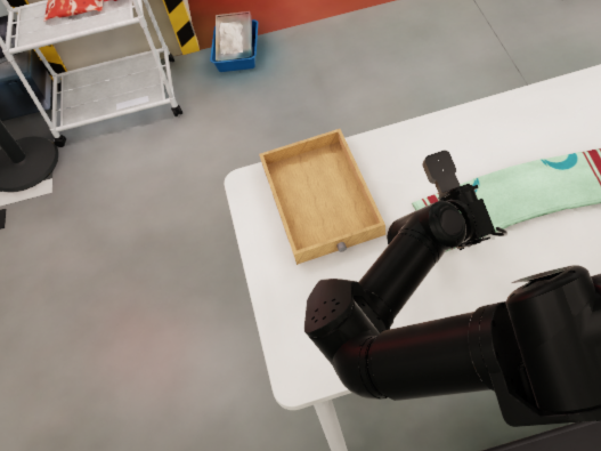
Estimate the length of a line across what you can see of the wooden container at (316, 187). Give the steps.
Actual span ≈ 20.0 cm
Opposite edges: (278, 210), (364, 181)
Span in the image = sqrt((364 - 278)^2 + (210 - 181)^2) = 91 px
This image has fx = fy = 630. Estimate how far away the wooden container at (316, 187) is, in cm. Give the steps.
Distance from the camera = focal length * actual span / span in the image = 630 * 20.0 / 91 = 138.5 cm
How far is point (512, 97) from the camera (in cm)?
153.7
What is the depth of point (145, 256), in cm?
236.7
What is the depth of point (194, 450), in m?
1.91
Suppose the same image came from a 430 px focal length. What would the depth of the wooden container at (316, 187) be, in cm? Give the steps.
Distance from the camera = focal length * actual span / span in the image = 430 * 20.0 / 91 = 94.5 cm
